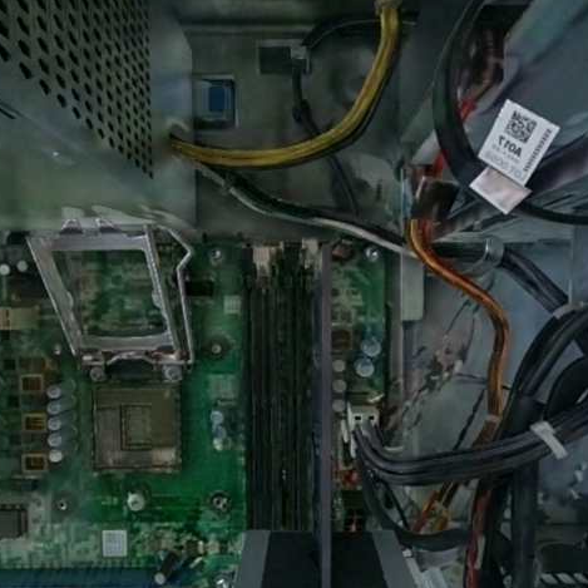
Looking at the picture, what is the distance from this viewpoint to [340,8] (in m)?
0.140

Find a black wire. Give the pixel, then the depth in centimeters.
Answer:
(567,553), 10.0 centimeters

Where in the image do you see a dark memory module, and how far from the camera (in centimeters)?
(325,423), 4.3 centimeters

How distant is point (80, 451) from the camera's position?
13.8 centimetres

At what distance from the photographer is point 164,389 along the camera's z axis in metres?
0.134

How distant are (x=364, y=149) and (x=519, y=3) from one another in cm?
7.5

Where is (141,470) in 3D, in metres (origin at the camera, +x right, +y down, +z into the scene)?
(-0.071, 0.085, 0.133)

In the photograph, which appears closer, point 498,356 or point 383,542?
point 383,542

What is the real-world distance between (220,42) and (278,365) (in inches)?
6.36

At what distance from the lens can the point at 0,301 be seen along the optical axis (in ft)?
0.466

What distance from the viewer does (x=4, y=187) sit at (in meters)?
0.095

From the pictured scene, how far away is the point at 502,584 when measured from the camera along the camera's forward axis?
83 millimetres

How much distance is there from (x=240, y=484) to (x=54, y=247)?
131mm

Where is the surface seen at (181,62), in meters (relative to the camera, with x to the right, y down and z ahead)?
(-0.049, -0.101, 0.139)

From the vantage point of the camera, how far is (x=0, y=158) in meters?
0.076

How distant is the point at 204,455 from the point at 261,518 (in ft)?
0.129

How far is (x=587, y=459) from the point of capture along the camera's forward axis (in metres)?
0.143

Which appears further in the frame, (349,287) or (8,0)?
(349,287)
